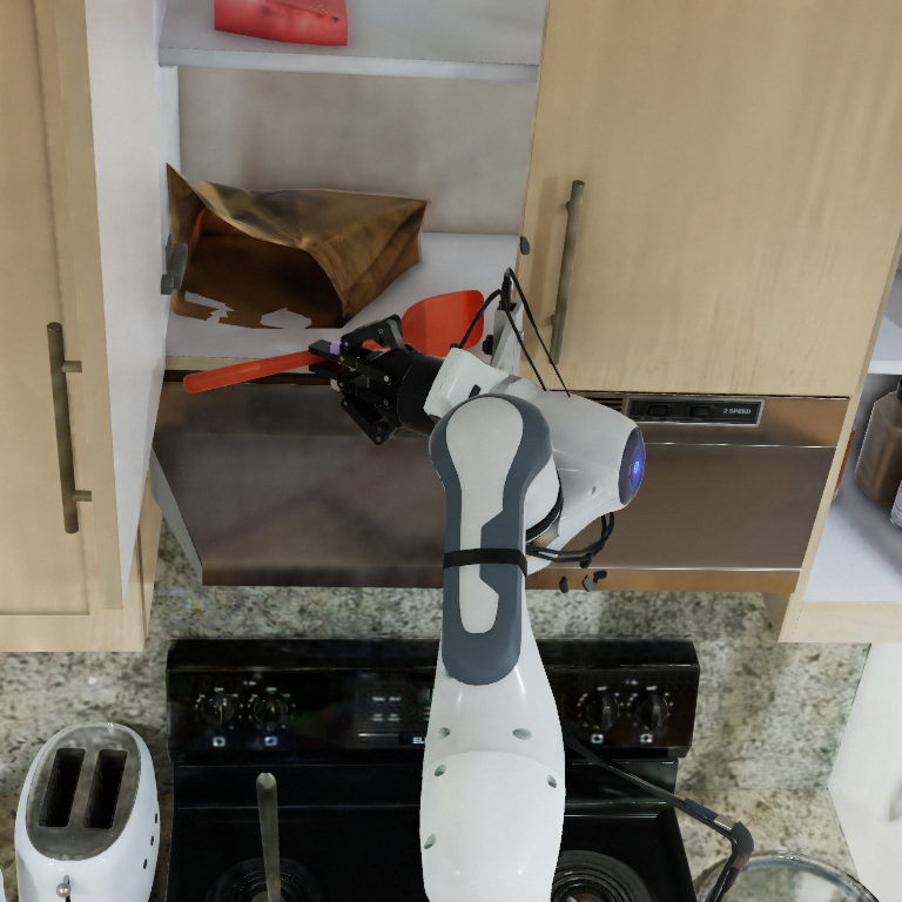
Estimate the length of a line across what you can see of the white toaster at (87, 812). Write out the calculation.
Physical span ≈ 20.4 cm
Endpoints: (17, 812), (159, 812)
Span in pixels = 159 - 17 = 142 px
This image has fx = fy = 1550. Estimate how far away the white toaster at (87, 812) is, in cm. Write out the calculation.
Distance from the camera = focal length * physical span / span in pixels = 1550 * 20.4 / 142 = 222.7 cm
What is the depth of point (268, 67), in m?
1.48
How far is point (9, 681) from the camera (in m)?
2.21
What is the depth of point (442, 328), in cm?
159.7
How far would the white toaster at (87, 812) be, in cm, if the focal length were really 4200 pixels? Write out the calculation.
Distance from the camera = focal length * physical span / span in pixels = 4200 * 20.4 / 142 = 603.4 cm
